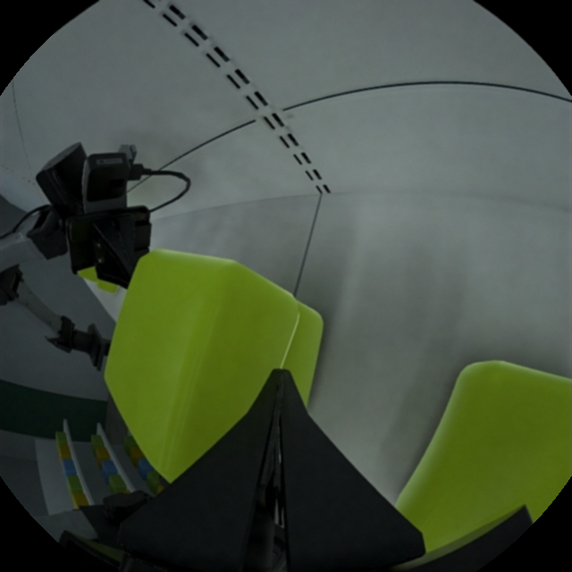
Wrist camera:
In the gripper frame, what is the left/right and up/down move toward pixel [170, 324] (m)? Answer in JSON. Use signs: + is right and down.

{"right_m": -0.052, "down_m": -0.016}

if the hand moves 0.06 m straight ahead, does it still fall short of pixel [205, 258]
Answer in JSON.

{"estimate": false}

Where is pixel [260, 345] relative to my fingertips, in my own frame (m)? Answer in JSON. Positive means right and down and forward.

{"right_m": -0.009, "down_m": -0.004, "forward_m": 0.020}

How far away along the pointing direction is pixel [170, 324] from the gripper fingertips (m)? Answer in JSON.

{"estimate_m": 0.017}

